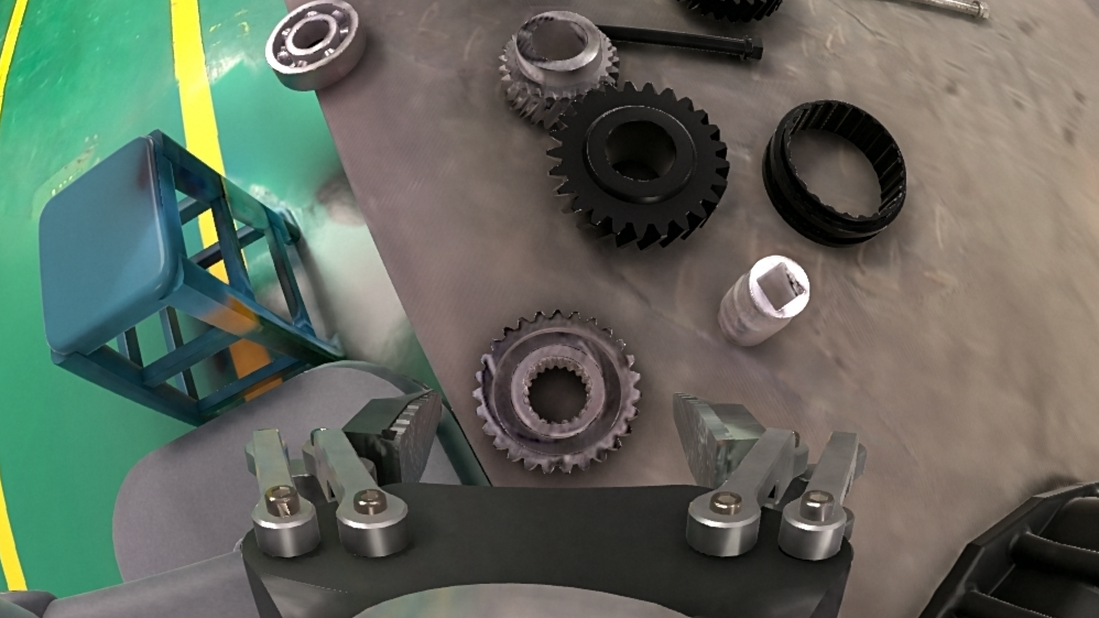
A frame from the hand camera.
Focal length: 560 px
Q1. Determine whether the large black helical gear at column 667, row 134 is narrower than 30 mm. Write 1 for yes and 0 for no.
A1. 0

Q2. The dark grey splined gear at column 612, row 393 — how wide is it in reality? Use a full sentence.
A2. The dark grey splined gear at column 612, row 393 measures 54 mm across.

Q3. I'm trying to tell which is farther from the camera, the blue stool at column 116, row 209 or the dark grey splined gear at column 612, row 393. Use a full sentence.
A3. Of the two, the blue stool at column 116, row 209 and the dark grey splined gear at column 612, row 393, the farther is the blue stool.

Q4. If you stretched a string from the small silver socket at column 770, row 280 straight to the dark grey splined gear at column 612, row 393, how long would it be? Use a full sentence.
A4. The segment joining the small silver socket at column 770, row 280 and the dark grey splined gear at column 612, row 393 has a length of 71 mm.

